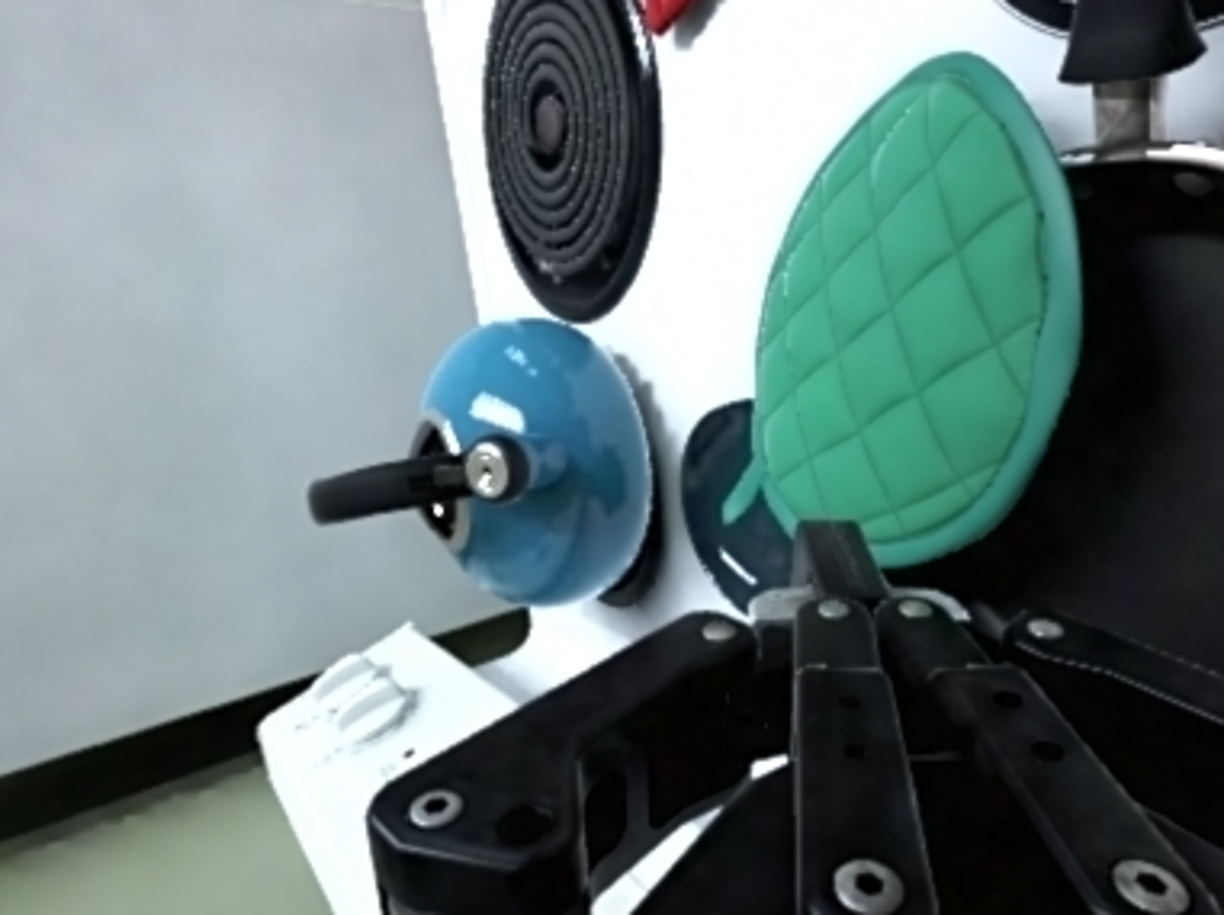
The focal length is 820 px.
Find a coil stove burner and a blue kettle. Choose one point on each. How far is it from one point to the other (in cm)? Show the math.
Coil stove burner: at (512, 113), depth ~ 58.4 cm
Blue kettle: at (573, 518), depth ~ 49.2 cm
Offset across the image ~ 29.3 cm
Depth offset = 58.4 - 49.2 = 9.2 cm
Straight-line distance = sqrt(offset across the image**2 + depth offset**2) = sqrt(29.3**2 + 9.2**2) = 30.7 cm
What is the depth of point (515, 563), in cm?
50.9
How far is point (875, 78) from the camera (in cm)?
35.1
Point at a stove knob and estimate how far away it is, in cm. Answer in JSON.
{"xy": [364, 720], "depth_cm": 57.2}
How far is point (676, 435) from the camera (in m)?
0.53
